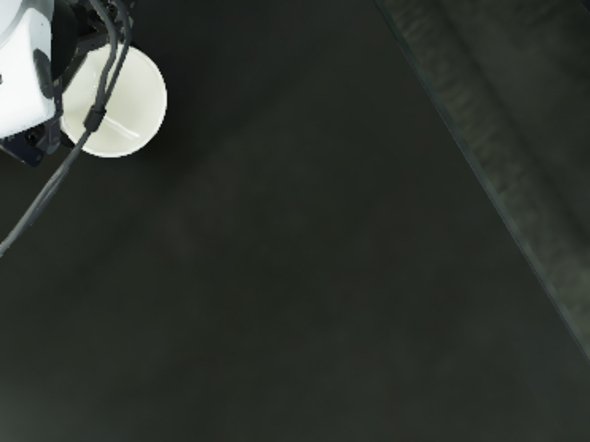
<question>What's the z-distance of the surface at (587, 406) from the camera, in m? Reply in plain English.</question>
<answer>The z-distance from the camera to the surface at (587, 406) is 1.12m.</answer>
<question>The surface at (522, 185) and the surface at (455, 153): which is further from the camera? Reply in plain English.</question>
<answer>From the camera's viewpoint, the farther of the surface at (522, 185) and the surface at (455, 153) is the surface at (522, 185).</answer>
<question>What is the distance between the camera and the surface at (50, 89), in m? Reply in plain English.</question>
<answer>Relative to the camera, the surface at (50, 89) sits at a depth of 1.22m.</answer>
